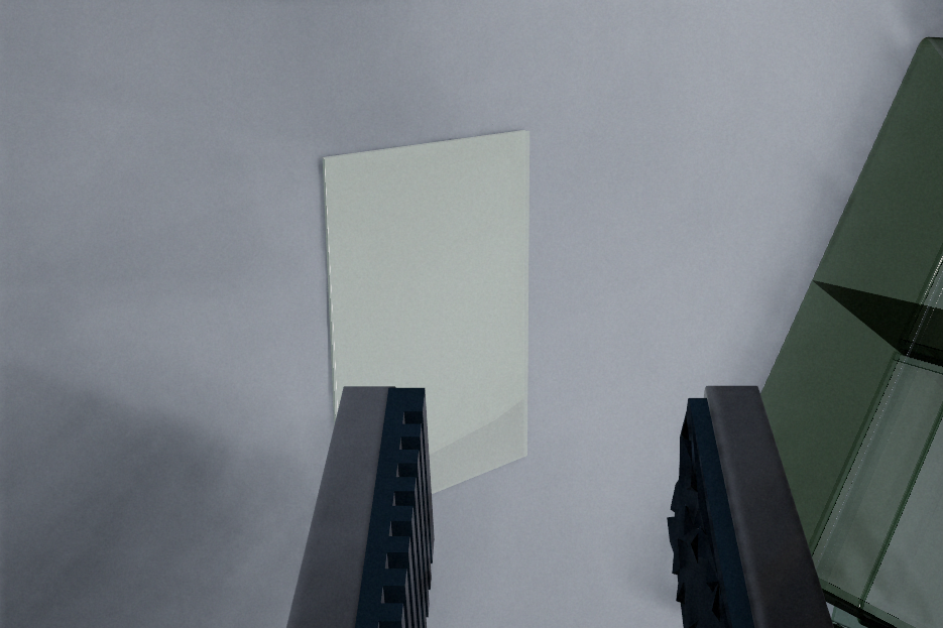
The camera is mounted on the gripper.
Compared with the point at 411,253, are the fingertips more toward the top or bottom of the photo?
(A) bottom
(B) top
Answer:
A
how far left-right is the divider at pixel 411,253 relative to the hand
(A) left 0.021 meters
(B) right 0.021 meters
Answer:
A
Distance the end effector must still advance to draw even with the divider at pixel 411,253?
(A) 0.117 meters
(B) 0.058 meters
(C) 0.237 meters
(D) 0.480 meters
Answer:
B
